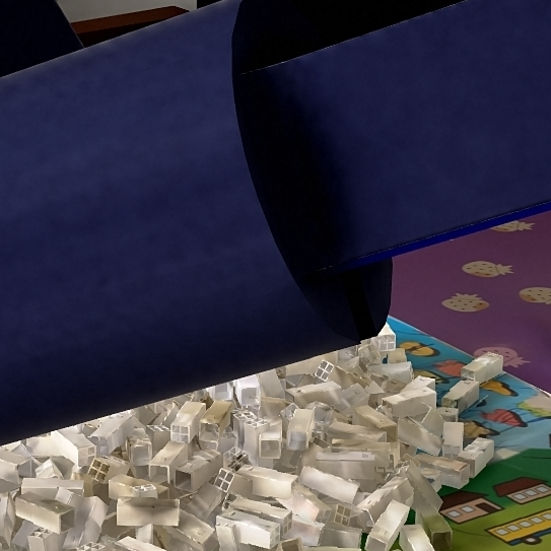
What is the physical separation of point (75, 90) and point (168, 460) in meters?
0.591

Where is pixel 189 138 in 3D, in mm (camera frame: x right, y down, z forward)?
(-16, -25, 446)

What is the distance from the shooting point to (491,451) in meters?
1.135

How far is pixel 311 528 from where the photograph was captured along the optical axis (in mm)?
1029

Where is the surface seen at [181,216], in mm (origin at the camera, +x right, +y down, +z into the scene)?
(-18, -11, 447)

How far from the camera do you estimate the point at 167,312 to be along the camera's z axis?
0.456 m

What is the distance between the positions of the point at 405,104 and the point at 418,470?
0.638 m

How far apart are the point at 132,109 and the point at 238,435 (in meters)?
0.632

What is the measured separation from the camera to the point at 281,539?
1.033m

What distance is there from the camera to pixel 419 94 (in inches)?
17.40

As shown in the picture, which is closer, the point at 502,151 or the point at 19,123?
the point at 502,151

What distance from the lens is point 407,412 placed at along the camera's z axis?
44.83 inches

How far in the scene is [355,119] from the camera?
0.448 metres

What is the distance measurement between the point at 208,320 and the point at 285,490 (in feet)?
1.942

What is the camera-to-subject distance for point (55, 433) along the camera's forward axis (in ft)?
3.461

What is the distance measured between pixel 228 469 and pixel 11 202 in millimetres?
622

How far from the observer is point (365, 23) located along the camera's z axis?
8.975ft

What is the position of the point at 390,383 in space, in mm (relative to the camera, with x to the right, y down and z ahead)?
(58, 54, 1200)

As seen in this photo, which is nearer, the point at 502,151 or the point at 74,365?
the point at 502,151
